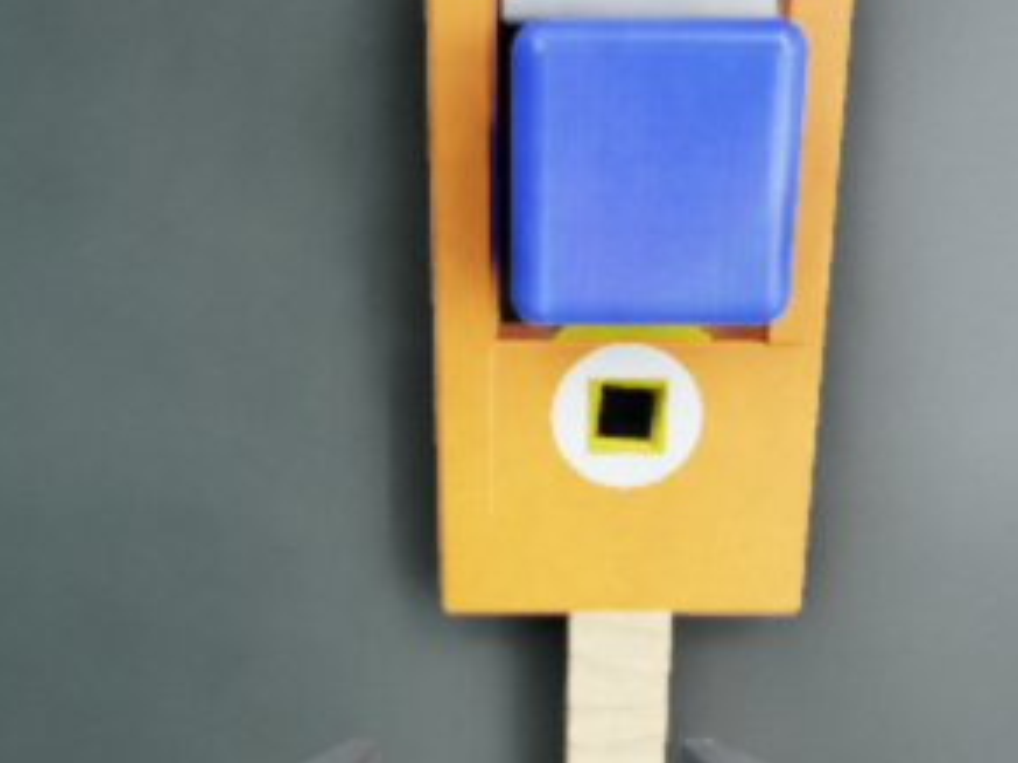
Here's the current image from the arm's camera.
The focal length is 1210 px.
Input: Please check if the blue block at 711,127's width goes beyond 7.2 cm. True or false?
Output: False.
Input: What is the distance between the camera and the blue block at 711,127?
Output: 16.1 cm.
